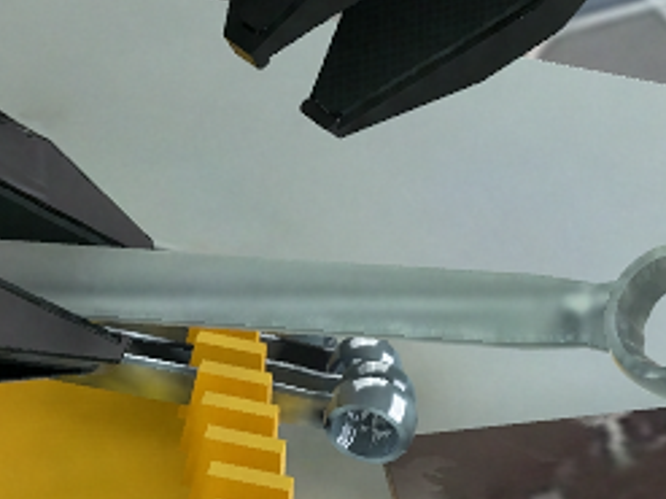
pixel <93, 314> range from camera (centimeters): 71.5
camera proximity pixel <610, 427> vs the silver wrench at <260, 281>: silver wrench at <260, 281>
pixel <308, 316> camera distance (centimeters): 69.9
